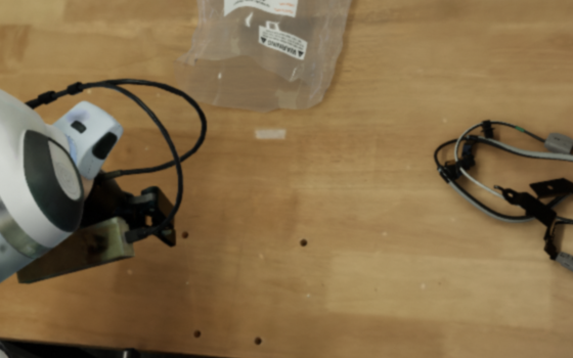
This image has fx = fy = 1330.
### Which object lies further away from the lens, pixel <79, 251> or pixel <510, 121>?
Pixel <510, 121>.

### What's the depth to pixel <385, 353>?
Approx. 157 centimeters.

### Estimate depth: the clear plastic packaging bag @ <288, 34>.
Approx. 166 centimeters.

### i need the depth for pixel <138, 275>
Approx. 170 centimeters.

### Where along the depth axis is pixel <492, 72>, counting from the camera?
Approx. 165 centimeters.

### Please report the distance between the lens and pixel <306, 272>.
Approx. 164 centimeters.

### How far into the scene is pixel <303, 348>, counting from the camera?
Approx. 161 centimeters.

